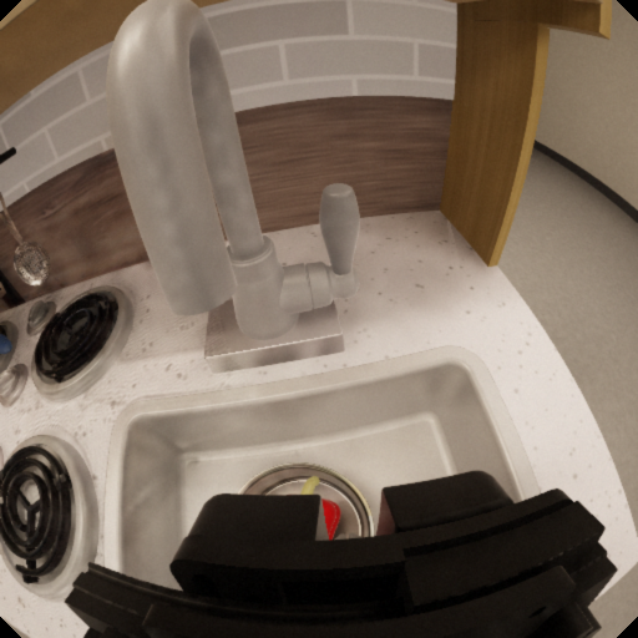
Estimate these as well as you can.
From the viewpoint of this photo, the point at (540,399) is 0.158 meters away.
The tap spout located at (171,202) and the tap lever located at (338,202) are 0.103 meters apart.
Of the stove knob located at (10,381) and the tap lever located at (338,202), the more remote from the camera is the stove knob.
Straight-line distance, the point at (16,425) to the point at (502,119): 0.492 meters.
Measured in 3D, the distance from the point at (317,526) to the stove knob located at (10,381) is 0.349 meters.
